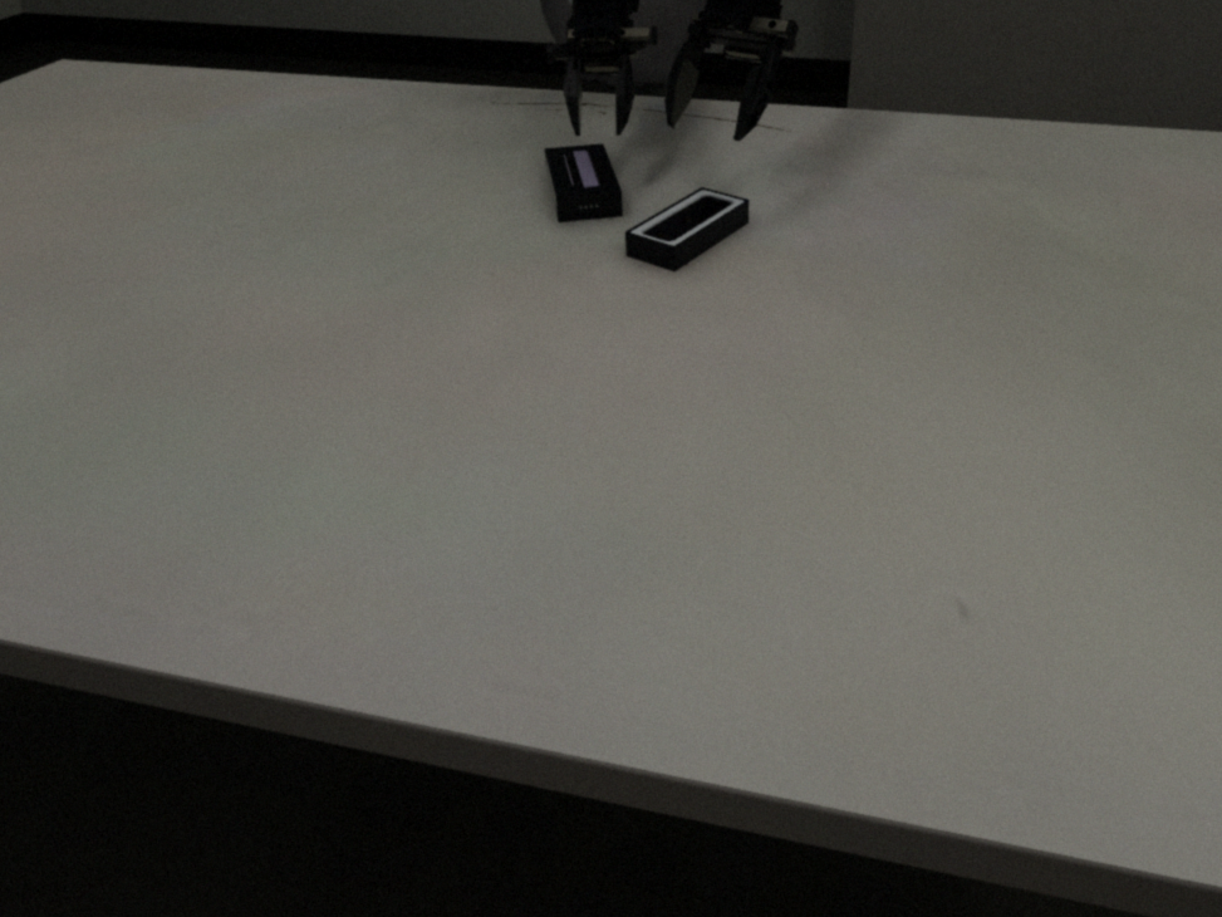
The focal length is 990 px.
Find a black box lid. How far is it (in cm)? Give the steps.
Pixel: (574, 185)
Endpoints: (550, 185), (616, 179)
Apparent size = √((616 - 550)² + (185 - 179)²) = 66 px
True size ≈ 5.5 cm
Distance = focal length × true size / apparent size = 990 × 5.5 / 66 = 82.5 cm
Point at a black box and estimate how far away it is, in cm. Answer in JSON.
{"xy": [710, 236], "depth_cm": 76.5}
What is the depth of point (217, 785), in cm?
125.3
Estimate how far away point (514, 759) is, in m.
0.402
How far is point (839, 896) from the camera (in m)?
1.125
